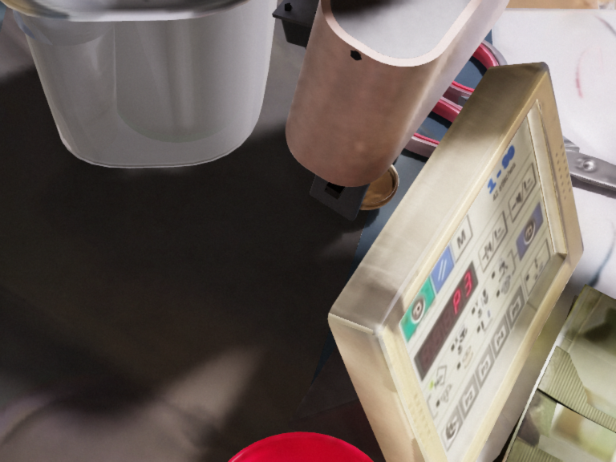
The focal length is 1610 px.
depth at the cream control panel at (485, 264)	684 millimetres
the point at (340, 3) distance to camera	611 millimetres
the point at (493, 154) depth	651 millimetres
